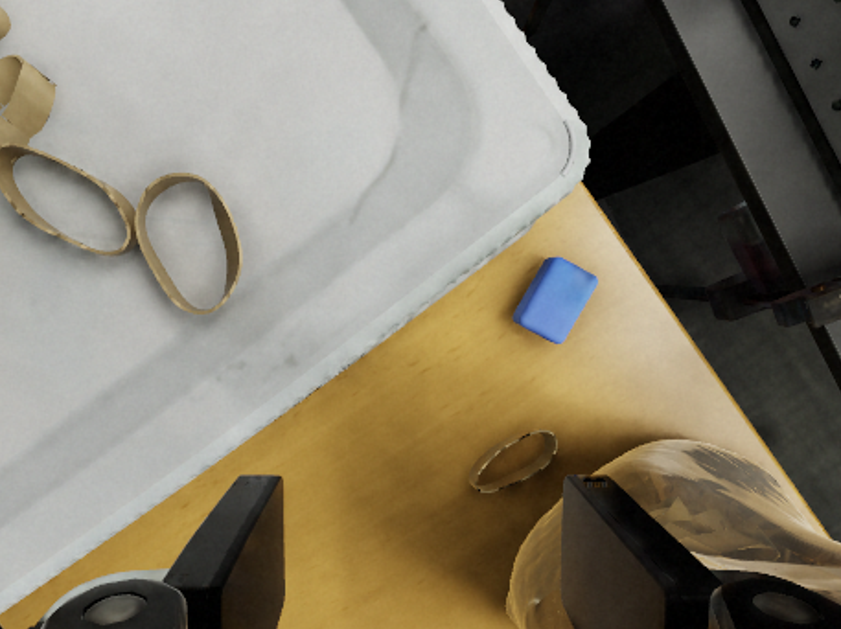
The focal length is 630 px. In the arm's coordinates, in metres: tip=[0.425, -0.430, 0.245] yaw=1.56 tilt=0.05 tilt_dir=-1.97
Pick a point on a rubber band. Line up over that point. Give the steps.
Rubber band: at (516, 479)
Where the gripper would land: (420, 344)
Error right in the picture ~ 0.057 m
Error up in the picture ~ -0.078 m
Picture right, in the arm's axes = (cos(yaw), sin(yaw)) = (cos(1.56), sin(1.56)) = (0.011, 1.000)
Picture up, in the arm's axes = (-sin(yaw), cos(yaw)) = (-1.000, 0.011)
Move = error right * picture right + error up * picture up = 0.057 * (0.011, 1.000) + (-0.078) * (-1.000, 0.011) = (0.079, 0.056) m
New position = tip + move = (0.425, -0.430) + (0.079, 0.056) = (0.504, -0.374) m
Distance to move = sqrt(0.079**2 + 0.056**2) = 0.097 m
Lined up before moving (within 0.02 m)? 0.097 >= 0.02, so no
